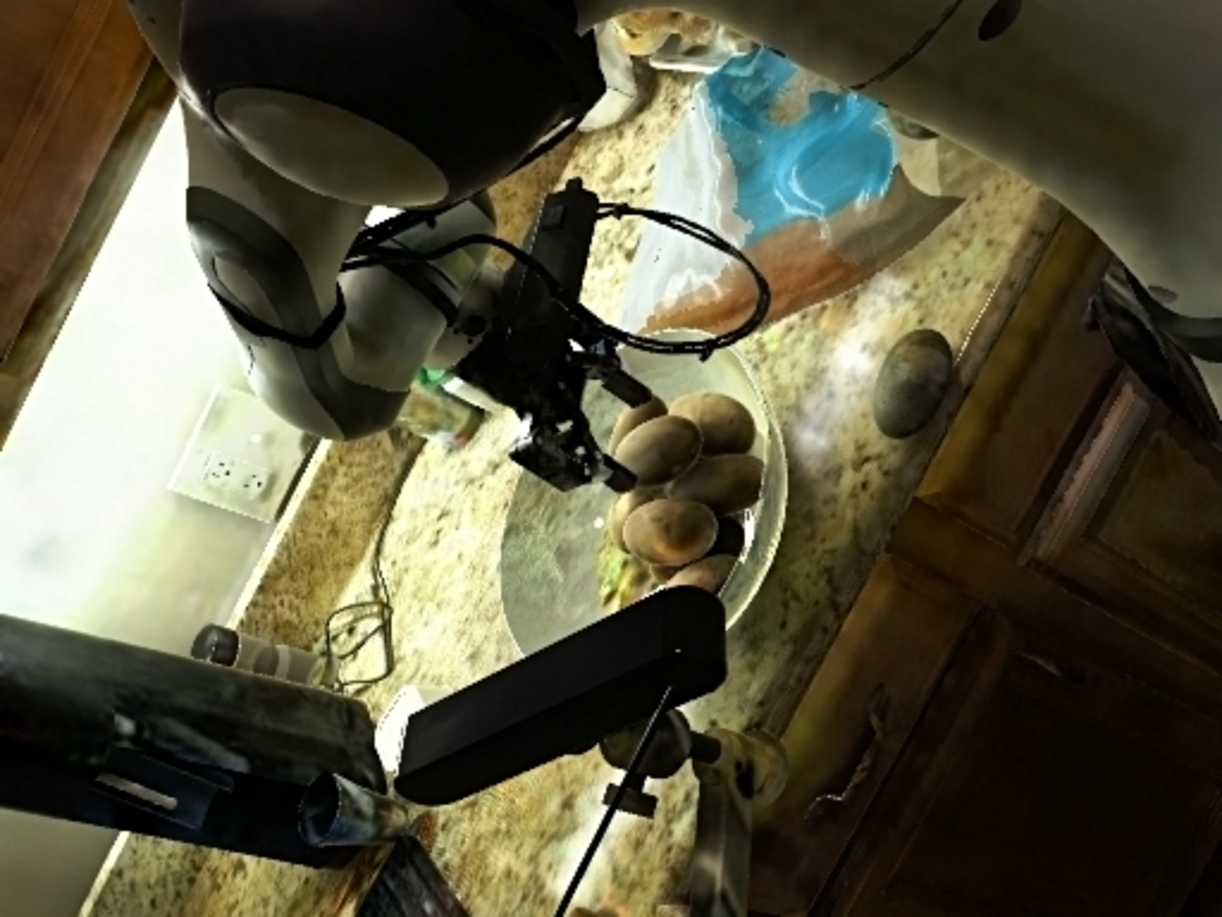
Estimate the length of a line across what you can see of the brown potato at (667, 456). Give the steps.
Actual span ≈ 4.9 cm
Opposite edges: (641, 425), (683, 474)
Apparent span = √((683 − 641)² + (474 − 425)²) = 65 px
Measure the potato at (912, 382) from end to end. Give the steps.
Actual span ≈ 8.2 cm
Opposite edges: (893, 439), (930, 329)
Apparent span = √((930 − 893)² + (439 − 329)²) = 116 px
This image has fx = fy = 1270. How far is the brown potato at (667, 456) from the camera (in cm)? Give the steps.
Depth = focal length × actual span / apparent span = 1270 × 4.9 / 65 = 95.7 cm
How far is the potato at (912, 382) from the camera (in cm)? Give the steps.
Depth = focal length × actual span / apparent span = 1270 × 8.2 / 116 = 89.8 cm
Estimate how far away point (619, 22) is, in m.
1.229
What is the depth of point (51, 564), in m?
1.285
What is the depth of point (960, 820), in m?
1.163
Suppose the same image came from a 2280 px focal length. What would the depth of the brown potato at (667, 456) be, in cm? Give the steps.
Depth = focal length × actual span / apparent span = 2280 × 4.9 / 65 = 171.9 cm
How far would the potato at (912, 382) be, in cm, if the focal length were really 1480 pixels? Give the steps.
Depth = focal length × actual span / apparent span = 1480 × 8.2 / 116 = 104.6 cm
